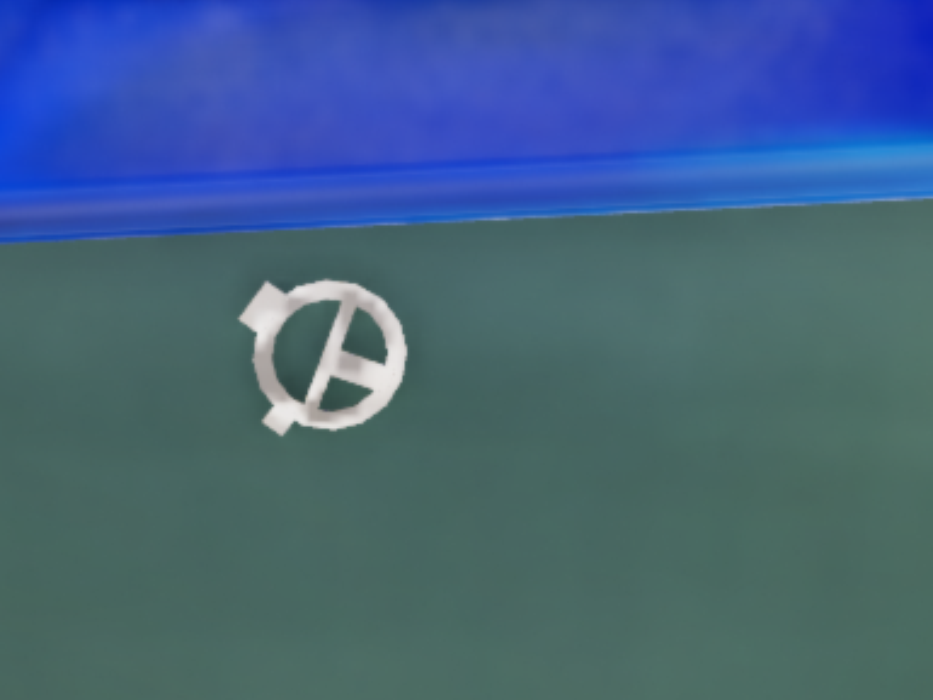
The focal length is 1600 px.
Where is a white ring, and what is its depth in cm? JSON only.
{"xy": [260, 316], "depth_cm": 17.2}
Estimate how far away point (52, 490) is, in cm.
18.0
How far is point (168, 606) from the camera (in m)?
0.184
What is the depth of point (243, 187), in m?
0.126
